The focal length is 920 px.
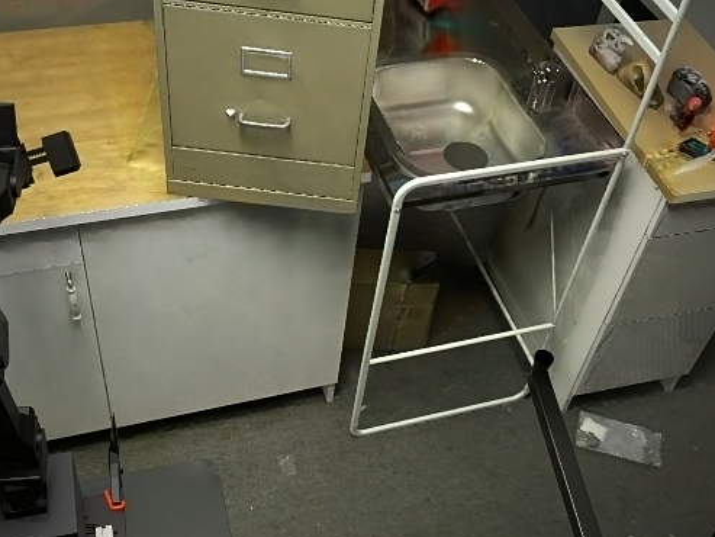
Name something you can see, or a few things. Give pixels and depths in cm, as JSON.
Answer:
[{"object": "clear bag", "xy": [620, 439], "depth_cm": 264.6}]

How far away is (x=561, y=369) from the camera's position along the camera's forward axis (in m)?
2.64

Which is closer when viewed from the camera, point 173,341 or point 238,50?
point 238,50

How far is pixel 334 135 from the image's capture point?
1.72m

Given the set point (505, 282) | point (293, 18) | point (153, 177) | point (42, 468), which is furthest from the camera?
point (505, 282)

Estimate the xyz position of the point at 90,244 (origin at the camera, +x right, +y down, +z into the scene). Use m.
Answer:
(-0.547, -0.049, 1.889)

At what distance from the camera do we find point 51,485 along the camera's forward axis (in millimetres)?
1396

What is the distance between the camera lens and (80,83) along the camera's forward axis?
2.06 metres

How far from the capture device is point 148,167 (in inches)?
74.70

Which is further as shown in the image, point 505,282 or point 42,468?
point 505,282

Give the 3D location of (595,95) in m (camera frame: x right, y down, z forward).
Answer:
(0.583, -0.425, 2.260)

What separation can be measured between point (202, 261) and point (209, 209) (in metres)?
0.16

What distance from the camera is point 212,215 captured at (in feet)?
6.35

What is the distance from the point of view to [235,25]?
5.111ft

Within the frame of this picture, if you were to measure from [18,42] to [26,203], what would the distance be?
21.67 inches

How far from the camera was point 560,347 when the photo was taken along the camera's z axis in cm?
263.2

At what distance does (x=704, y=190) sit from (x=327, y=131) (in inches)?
34.75

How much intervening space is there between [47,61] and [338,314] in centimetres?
90.8
